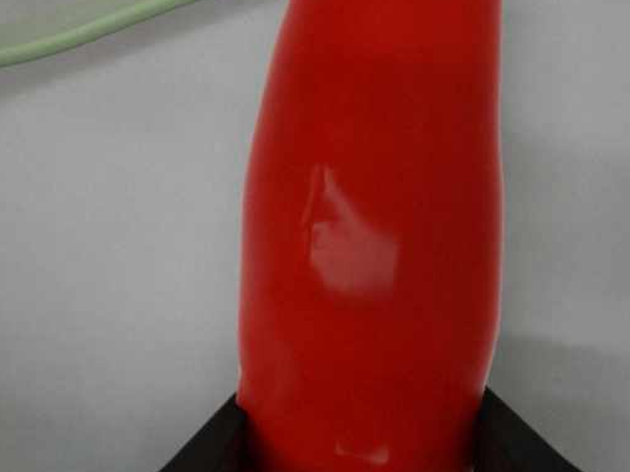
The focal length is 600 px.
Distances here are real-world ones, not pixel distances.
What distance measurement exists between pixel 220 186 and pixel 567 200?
0.09 m

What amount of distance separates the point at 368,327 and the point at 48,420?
11.5 cm

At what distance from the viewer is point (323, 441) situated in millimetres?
83

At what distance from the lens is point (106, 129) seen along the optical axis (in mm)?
161

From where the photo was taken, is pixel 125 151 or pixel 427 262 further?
pixel 125 151

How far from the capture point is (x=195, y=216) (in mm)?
158

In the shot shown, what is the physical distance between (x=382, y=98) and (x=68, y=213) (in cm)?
11.1

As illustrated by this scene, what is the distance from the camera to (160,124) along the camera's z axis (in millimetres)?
160

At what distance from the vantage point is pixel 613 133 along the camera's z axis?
0.500ft

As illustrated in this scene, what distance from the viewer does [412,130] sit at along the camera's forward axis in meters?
0.08

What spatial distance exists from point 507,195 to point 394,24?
3.39 inches

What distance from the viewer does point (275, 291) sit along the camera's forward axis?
0.08 m

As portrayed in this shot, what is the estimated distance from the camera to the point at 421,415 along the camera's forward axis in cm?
8.1

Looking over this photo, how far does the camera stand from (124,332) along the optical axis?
6.21 inches

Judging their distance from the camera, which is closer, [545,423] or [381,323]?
[381,323]

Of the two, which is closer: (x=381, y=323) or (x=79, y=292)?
(x=381, y=323)

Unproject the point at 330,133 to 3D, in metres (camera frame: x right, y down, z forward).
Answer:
(0.002, -0.014, 0.079)

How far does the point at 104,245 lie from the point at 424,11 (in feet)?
0.36

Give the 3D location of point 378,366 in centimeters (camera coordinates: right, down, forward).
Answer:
(0.8, 1.7, 7.9)

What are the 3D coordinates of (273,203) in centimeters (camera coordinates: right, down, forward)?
(-0.6, -0.5, 8.5)

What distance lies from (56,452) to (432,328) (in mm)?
121
